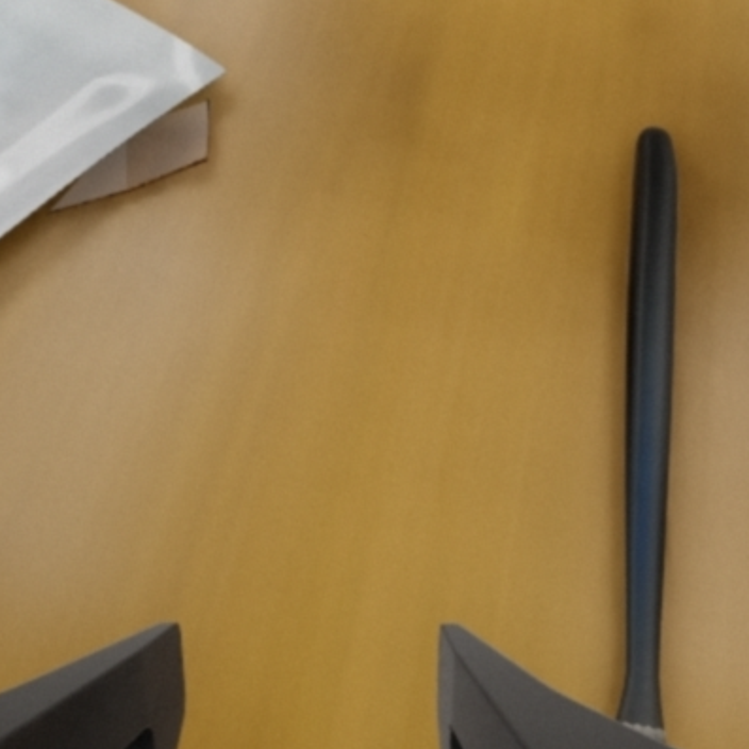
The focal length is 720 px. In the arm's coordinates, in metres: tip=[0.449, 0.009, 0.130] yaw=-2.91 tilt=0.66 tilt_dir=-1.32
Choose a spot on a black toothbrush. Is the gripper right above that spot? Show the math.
Black toothbrush: pixel (644, 227)
Spot straight below the gripper: (333, 676)
Error right in the image ≈ 0.080 m
Error up in the image ≈ 0.109 m
Image right, in the arm's axes = (cos(yaw), sin(yaw)) = (cos(-2.91), sin(-2.91)) = (-0.973, -0.230)
Image up, in the arm's axes = (-sin(yaw), cos(yaw)) = (0.230, -0.973)
Move = error right × image right + error up × image up = 0.080 × (-0.973, -0.230) + 0.109 × (0.230, -0.973) = (-0.053, -0.124) m
New position = tip + move = (0.449, 0.009) + (-0.053, -0.124) = (0.396, -0.115) m
Length of the move = √((-0.053)² + (-0.124)²) = 0.135 m
Lined up (within 0.02 m)? 0.135 ≥ 0.02, so no
